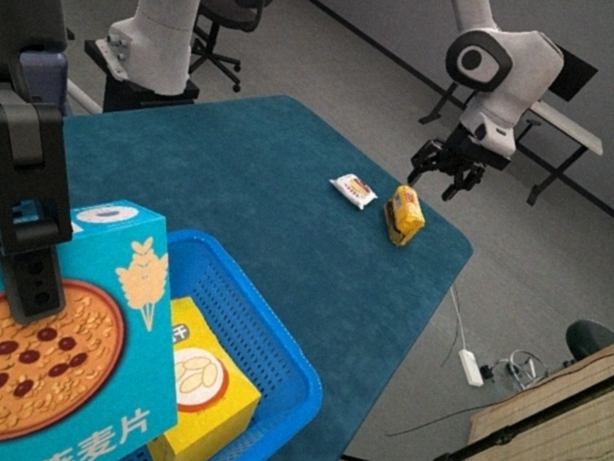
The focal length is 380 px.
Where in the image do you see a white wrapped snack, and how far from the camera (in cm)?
(347, 183), 89.8 cm

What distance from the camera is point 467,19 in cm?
74.1

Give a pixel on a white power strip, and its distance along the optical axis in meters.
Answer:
[475,373], 1.822 meters

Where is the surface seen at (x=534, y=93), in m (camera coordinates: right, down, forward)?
(0.384, -0.232, 0.654)

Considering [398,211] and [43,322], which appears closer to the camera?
[43,322]

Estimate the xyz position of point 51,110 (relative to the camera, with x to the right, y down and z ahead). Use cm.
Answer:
(-9.3, -4.3, 13.7)

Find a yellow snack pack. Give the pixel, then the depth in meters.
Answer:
[401,227], 0.835 meters

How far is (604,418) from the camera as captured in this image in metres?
1.066

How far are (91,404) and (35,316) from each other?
76 mm

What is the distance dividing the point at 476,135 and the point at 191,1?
0.601m

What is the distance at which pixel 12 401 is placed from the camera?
194 millimetres

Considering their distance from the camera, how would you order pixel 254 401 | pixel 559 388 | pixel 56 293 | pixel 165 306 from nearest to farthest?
pixel 56 293
pixel 165 306
pixel 254 401
pixel 559 388

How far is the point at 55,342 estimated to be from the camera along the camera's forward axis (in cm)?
20.1

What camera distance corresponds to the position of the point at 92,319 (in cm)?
21.2

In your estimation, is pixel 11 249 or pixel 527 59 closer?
pixel 11 249

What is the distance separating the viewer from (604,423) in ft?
3.458

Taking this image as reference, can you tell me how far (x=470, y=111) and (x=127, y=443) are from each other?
723 mm

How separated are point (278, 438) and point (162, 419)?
127 millimetres

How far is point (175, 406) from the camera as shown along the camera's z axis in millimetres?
278

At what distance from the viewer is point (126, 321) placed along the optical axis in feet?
0.750
